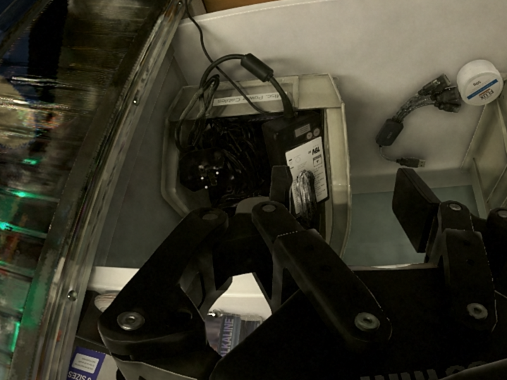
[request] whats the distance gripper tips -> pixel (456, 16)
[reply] 0.336 meters
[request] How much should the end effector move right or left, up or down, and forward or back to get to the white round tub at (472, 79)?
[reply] right: 0.222 meters; up: 0.023 meters; forward: 0.273 meters
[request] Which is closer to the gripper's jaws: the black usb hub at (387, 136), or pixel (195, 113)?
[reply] pixel (195, 113)
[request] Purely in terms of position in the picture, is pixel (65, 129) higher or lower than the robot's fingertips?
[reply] higher
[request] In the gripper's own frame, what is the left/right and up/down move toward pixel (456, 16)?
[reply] right: 0.185 meters; up: 0.098 meters
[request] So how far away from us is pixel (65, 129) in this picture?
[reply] 0.263 meters
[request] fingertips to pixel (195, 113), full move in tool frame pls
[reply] left: 0.121 meters; down: 0.031 meters; forward: 0.260 meters
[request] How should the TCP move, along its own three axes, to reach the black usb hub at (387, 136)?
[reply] right: 0.144 meters; down: 0.087 meters; forward: 0.367 meters
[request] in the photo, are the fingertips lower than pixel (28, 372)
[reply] no
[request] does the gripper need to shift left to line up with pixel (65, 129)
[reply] yes
